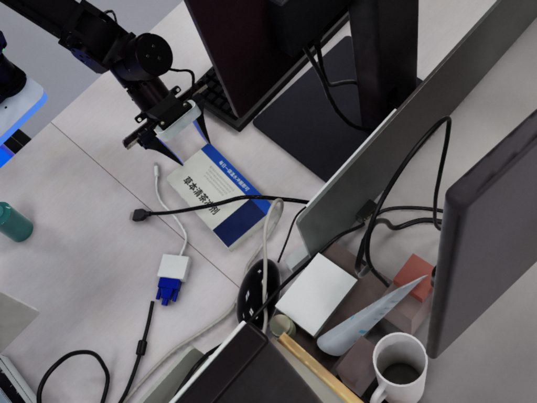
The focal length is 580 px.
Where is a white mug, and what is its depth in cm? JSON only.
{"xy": [403, 361], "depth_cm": 78.4}
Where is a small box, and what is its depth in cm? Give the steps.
Position in the image: (317, 305)
Opposite edges: (294, 322), (338, 266)
Size in the image = sqrt((338 - 294)^2 + (322 - 266)^2) = 71 px
Real size: about 9.9 cm
Distance from the camera = focal length * real size / size in the image = 580 * 9.9 / 71 = 80.9 cm
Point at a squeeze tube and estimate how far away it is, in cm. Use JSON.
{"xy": [334, 345], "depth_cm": 75.0}
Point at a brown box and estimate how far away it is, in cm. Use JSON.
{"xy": [358, 377], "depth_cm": 70.7}
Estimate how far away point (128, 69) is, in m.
0.879
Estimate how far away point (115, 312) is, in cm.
92.6
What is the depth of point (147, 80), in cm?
93.2
